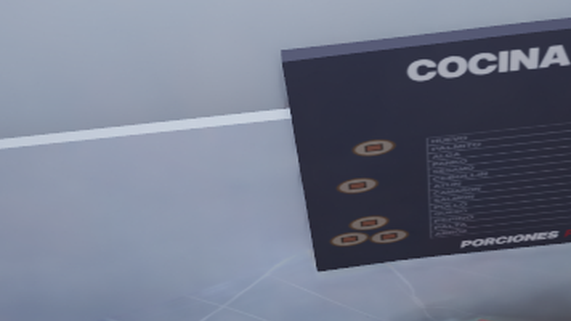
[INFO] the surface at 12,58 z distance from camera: 5.0 feet
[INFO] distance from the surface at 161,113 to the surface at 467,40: 1.0 feet
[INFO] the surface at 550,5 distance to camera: 5.0 feet
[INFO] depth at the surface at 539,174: 5.7 feet
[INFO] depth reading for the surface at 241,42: 5.1 feet
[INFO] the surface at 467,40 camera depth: 5.0 feet
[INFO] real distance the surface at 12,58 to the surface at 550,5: 1.6 feet
